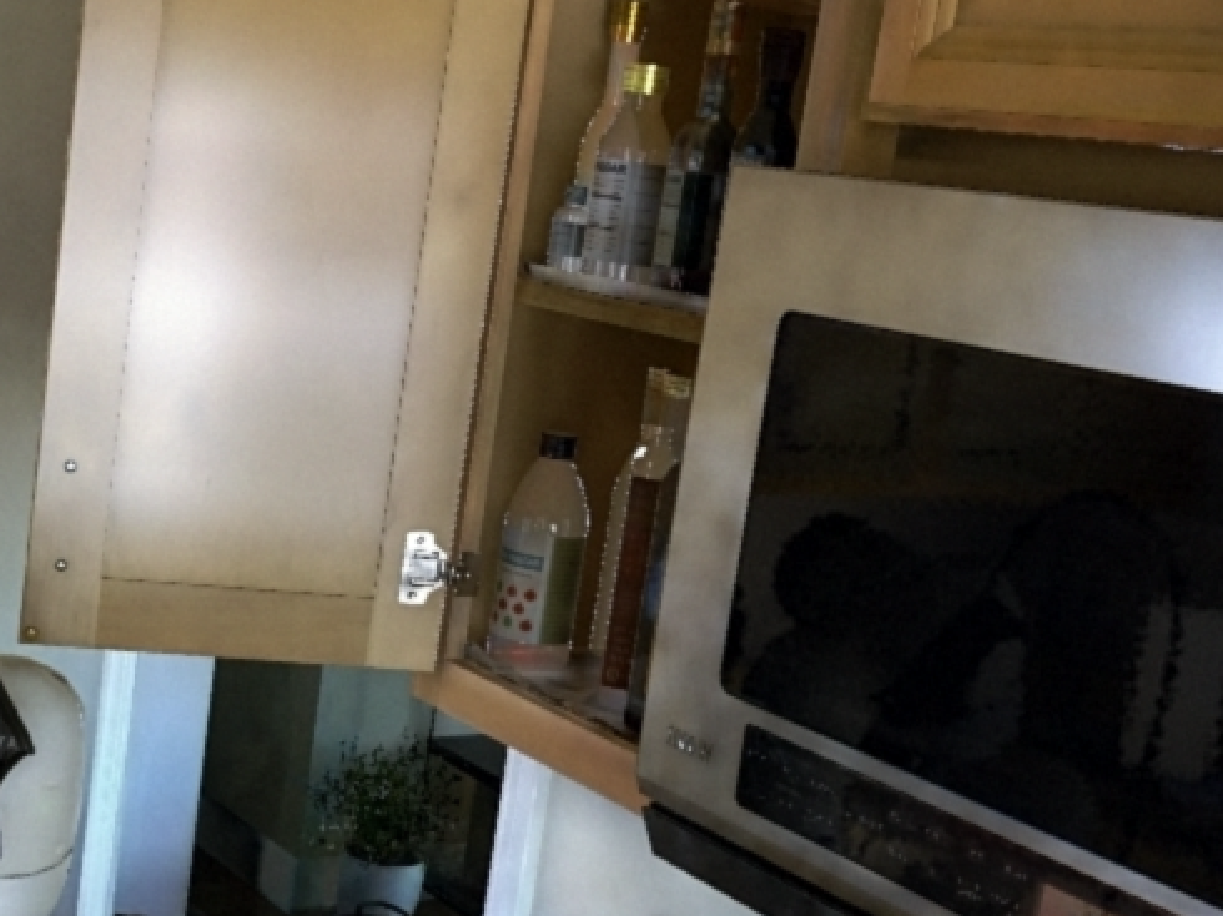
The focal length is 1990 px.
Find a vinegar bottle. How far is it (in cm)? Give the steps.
Location: (550, 495)
Edge pixels: (525, 668), (555, 459)
Apparent size = sqrt((555 - 525)^2 + (668 - 459)^2) = 211 px
Actual size: about 16.8 cm
Distance from the camera = focal length * actual size / apparent size = 1990 * 16.8 / 211 = 158.4 cm
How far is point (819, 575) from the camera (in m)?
1.105
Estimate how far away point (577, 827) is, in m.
1.931
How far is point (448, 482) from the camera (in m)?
1.547
